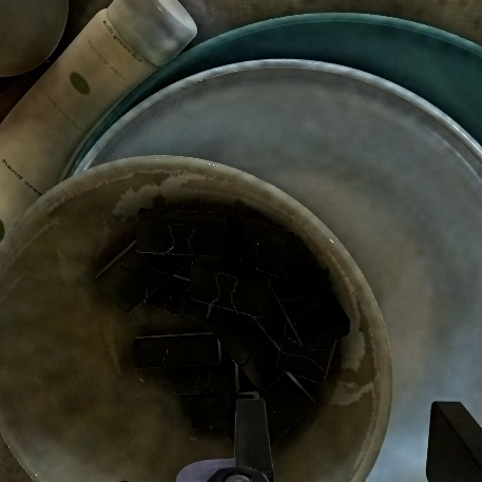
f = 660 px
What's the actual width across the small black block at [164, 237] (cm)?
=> 1.9 cm
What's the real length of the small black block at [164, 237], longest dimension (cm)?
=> 3.5 cm
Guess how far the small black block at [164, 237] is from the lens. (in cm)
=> 26.5 cm
